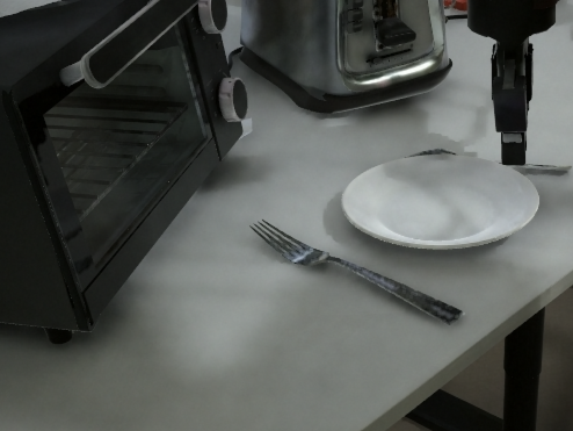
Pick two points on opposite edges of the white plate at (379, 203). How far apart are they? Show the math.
True span ≈ 17.1 cm
Opposite edges: (341, 201), (539, 201)
Span in the image = 539 − 341 = 198 px
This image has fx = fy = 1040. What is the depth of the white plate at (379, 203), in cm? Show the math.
Depth = focal length × true span / span in the image = 1040 × 17.1 / 198 = 89.8 cm
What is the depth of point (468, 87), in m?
1.176
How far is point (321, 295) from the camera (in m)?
0.815
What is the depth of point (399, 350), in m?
0.747
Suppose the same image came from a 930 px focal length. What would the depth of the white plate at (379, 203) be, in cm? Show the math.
Depth = focal length × true span / span in the image = 930 × 17.1 / 198 = 80.3 cm
